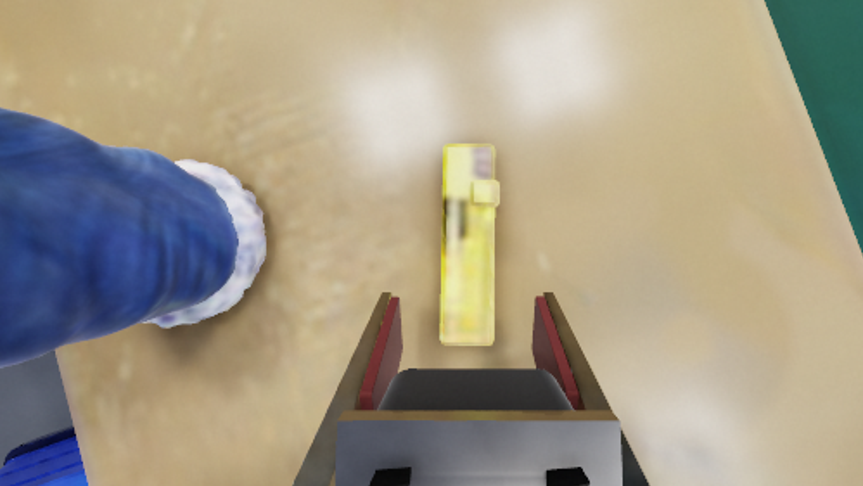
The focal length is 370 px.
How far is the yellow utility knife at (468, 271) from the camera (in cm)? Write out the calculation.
Actual span ≈ 9.1 cm
Edges: (467, 345), (471, 143)
Span in pixels = √((471 − 467)² + (345 − 143)²) = 202 px
Distance from the camera = focal length × actual span / span in pixels = 370 × 9.1 / 202 = 16.7 cm
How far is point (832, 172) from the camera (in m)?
0.184
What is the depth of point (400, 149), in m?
0.179
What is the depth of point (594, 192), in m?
0.178
